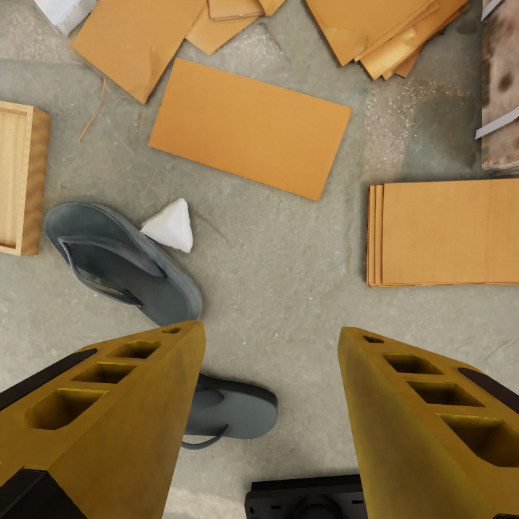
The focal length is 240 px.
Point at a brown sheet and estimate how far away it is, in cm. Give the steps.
Position in the image: (294, 163)
Endpoints: (162, 98), (335, 155)
Size in the image = sqrt((335 - 162)^2 + (155 - 98)^2) = 182 px
Real size ≈ 24.0 cm
Depth = focal length * real size / size in the image = 240 * 24.0 / 182 = 31.6 cm
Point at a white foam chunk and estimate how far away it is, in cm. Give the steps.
Position in the image: (176, 221)
Endpoints: (160, 213), (187, 252)
Size in the image = sqrt((187 - 160)^2 + (252 - 213)^2) = 47 px
Real size ≈ 6.0 cm
Depth = focal length * real size / size in the image = 240 * 6.0 / 47 = 30.6 cm
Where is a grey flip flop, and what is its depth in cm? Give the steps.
Position in the image: (96, 232)
Endpoints: (99, 293), (147, 237)
Size in the image = sqrt((147 - 99)^2 + (293 - 237)^2) = 74 px
Real size ≈ 9.1 cm
Depth = focal length * real size / size in the image = 240 * 9.1 / 74 = 29.5 cm
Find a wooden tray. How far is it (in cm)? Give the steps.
Position in the image: (24, 244)
Endpoints: (26, 255), (39, 109)
Size in the image = sqrt((39 - 26)^2 + (255 - 109)^2) = 147 px
Real size ≈ 20.0 cm
Depth = focal length * real size / size in the image = 240 * 20.0 / 147 = 32.7 cm
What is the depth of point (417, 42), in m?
0.286
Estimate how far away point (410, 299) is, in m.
0.321
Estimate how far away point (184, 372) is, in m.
0.078
